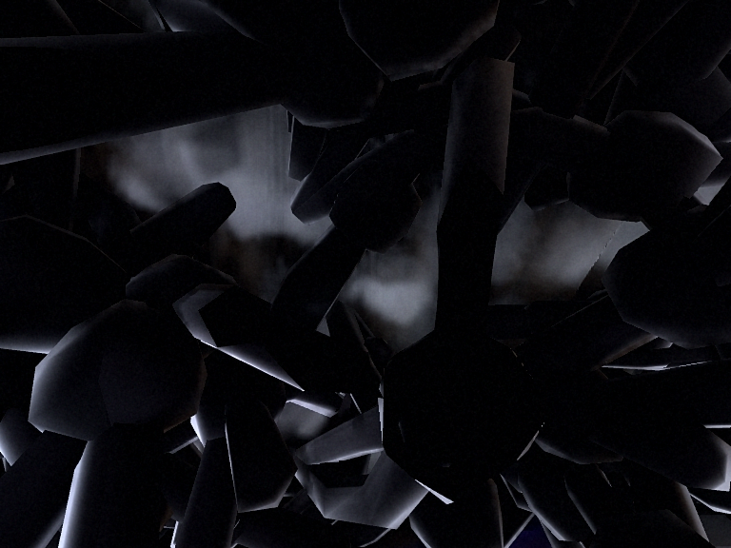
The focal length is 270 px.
Prompt: When you look at this picture and think about how far things are from the camera, which would you say is nearer, the spot at pixel (92, 502) or the spot at pixel (543, 225)?
Response: the spot at pixel (92, 502)

Prompt: Give the depth of the spot at pixel (117, 273) relative to the camera. No need to be exact.
Response: 2 cm

Prompt: The spot at pixel (456, 333) is how far from the camera? No need to be exact.
Response: 2 cm

Prompt: What is the distance between the spot at pixel (456, 333) and the spot at pixel (92, 502), measured point to point? No need to be exact.
Response: 2 cm

Prompt: Estimate the real-world distance between the spot at pixel (117, 273) and the spot at pixel (543, 225). No need to be exact.
Response: 4 cm

Prompt: camera to the spot at pixel (221, 314) distance pls
No need to be exact.
Response: 2 cm

Prompt: Need depth of the spot at pixel (152, 302) from the camera. No need to be exact.
Response: 2 cm

